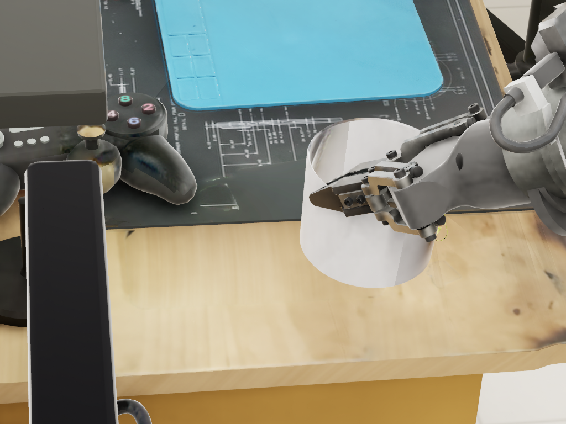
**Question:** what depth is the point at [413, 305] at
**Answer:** About 123 cm

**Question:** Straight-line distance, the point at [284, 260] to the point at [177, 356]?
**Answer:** About 12 cm

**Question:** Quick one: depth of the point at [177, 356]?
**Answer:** About 118 cm

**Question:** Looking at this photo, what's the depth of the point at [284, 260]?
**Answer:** About 126 cm

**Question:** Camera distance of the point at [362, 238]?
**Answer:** About 113 cm

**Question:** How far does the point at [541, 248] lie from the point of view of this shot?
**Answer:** About 127 cm

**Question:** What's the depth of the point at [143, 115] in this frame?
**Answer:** About 129 cm

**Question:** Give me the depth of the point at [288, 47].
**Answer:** About 144 cm

